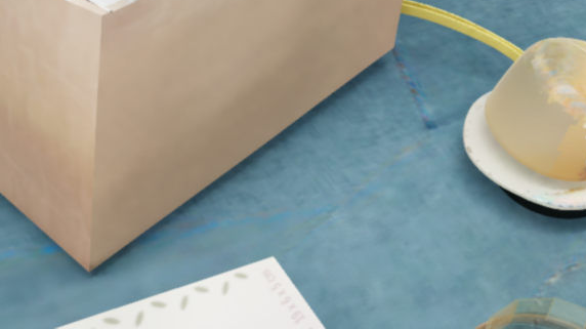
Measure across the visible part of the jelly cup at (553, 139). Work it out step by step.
Actual span ≈ 8.5 cm
Edges: (549, 38), (556, 208)
Span in pixels = sqrt((556 - 549)^2 + (208 - 38)^2) = 170 px
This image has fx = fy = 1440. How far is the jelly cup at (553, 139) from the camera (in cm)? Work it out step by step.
Depth = focal length * actual span / span in pixels = 1440 * 8.5 / 170 = 72.0 cm
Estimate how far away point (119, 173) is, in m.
0.62
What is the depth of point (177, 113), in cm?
63.2
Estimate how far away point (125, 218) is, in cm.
65.1
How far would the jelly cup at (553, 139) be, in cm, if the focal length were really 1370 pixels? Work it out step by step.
Depth = focal length * actual span / span in pixels = 1370 * 8.5 / 170 = 68.5 cm
